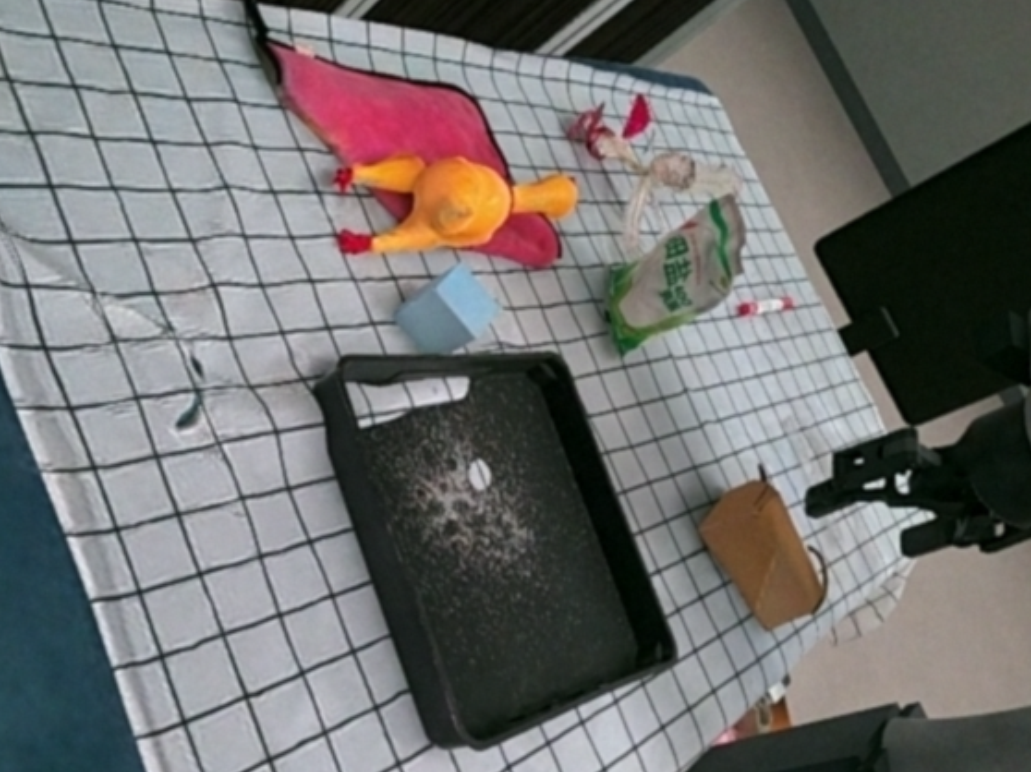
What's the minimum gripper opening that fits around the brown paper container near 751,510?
Somewhere near 76mm.
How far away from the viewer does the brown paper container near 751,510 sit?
It's 1015mm away.
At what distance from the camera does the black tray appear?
Approximately 782mm.
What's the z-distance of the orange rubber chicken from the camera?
I'd say 879mm.
